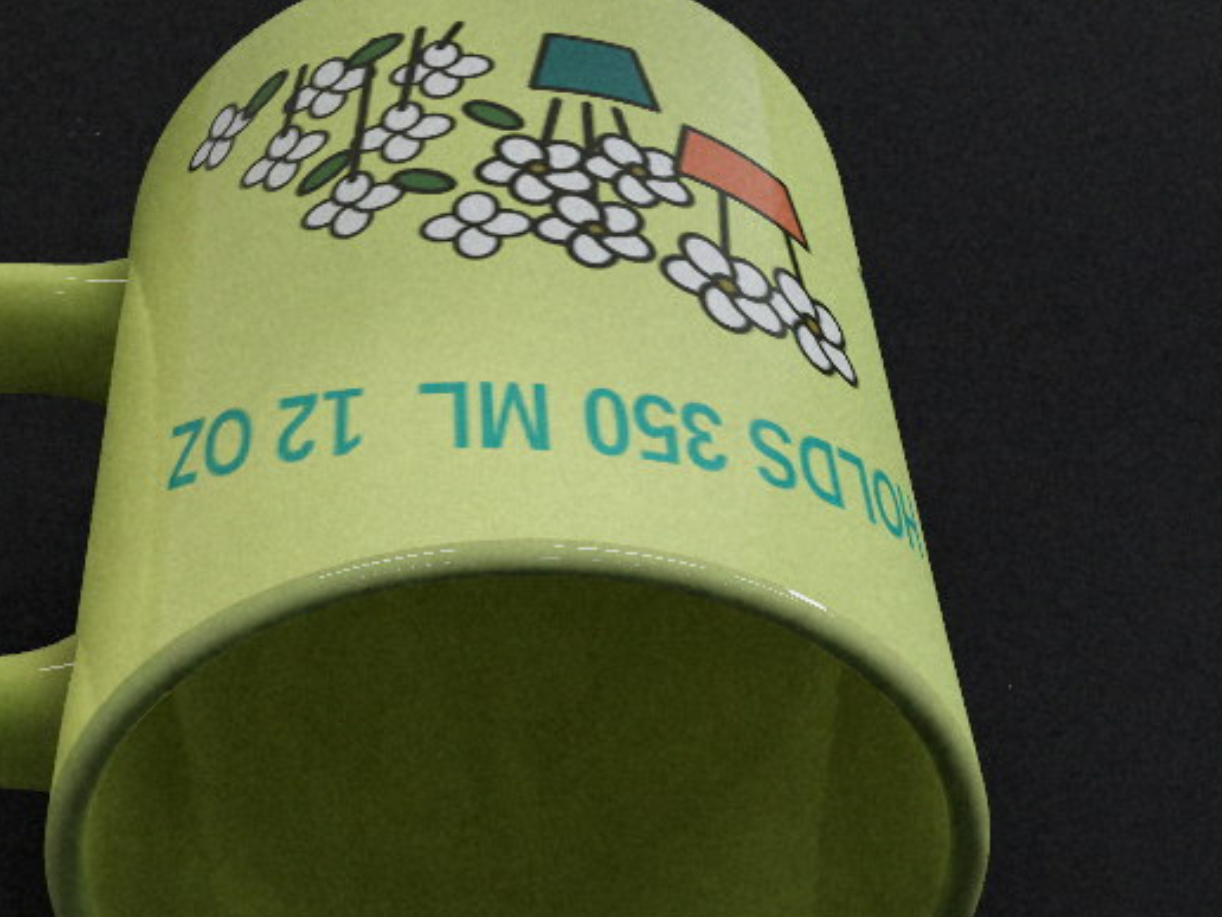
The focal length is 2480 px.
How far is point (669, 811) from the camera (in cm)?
27.7
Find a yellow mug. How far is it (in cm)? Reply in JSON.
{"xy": [671, 821], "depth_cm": 27.6}
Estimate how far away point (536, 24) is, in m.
0.253
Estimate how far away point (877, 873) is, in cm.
24.5
